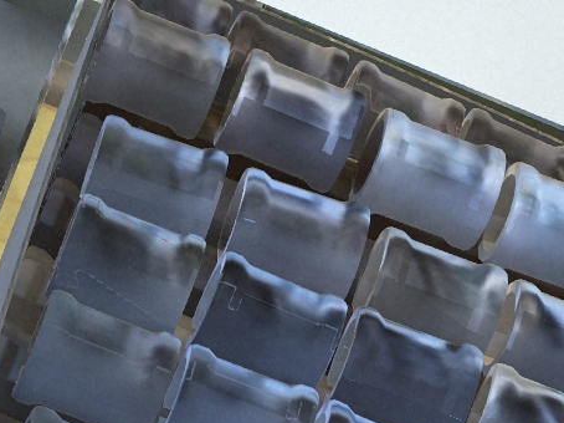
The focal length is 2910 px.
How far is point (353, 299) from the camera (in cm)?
88.3
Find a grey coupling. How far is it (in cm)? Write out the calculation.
Position in the image: (185, 66)
Endpoints: (137, 115), (173, 22)
Apparent span = sqrt((173 - 137)^2 + (115 - 22)^2) = 100 px
Actual span: about 3.1 cm
Distance = focal length * actual span / apparent span = 2910 * 3.1 / 100 = 90.2 cm
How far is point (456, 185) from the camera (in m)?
0.893
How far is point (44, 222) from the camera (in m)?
0.857
